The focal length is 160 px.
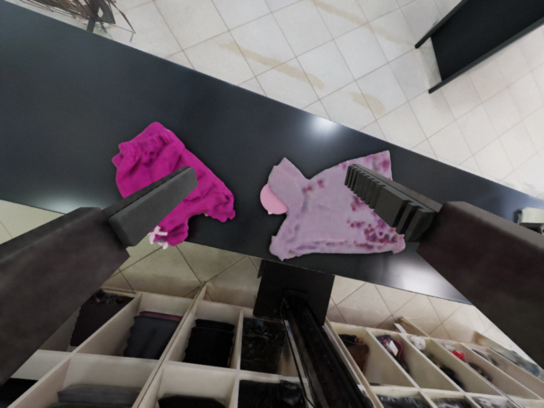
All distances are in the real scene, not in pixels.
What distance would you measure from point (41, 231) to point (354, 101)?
77.10 inches

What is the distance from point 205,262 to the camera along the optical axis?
1289 mm

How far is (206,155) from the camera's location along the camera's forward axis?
1.031 ft

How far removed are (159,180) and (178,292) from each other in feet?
5.07

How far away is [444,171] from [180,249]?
1.51 meters

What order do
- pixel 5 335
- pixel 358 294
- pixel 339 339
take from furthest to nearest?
pixel 358 294, pixel 339 339, pixel 5 335

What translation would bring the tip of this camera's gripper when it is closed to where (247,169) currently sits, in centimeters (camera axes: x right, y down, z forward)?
(-5.0, -5.4, 22.8)

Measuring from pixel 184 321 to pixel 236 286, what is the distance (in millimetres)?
493

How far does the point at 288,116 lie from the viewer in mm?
339

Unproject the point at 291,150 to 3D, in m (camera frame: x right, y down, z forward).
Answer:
(0.042, -0.115, 0.339)

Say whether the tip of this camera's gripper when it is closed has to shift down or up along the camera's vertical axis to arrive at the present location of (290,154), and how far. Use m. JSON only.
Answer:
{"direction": "up", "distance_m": 0.088}

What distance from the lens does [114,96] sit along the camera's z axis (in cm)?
29.3

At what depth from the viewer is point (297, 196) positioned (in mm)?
322

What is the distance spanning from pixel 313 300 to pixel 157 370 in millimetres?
861

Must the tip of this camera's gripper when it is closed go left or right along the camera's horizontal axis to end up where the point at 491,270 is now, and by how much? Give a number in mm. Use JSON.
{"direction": "right", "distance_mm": 50}

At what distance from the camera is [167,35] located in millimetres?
1272

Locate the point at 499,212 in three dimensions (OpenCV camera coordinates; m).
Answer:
(0.600, 0.023, 0.416)

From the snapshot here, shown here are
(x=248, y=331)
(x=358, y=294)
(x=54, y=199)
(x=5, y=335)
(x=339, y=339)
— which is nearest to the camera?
(x=5, y=335)

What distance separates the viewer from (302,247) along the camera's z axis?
0.32 meters

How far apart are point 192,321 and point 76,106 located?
1174 millimetres

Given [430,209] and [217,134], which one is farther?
[217,134]

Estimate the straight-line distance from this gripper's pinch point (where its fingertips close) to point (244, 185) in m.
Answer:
0.23

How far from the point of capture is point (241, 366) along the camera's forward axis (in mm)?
959

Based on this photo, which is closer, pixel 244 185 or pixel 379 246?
pixel 244 185

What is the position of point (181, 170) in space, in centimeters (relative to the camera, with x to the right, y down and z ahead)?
(-5.0, -1.8, 8.7)

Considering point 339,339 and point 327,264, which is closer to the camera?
point 327,264

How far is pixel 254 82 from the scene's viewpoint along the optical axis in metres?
1.37
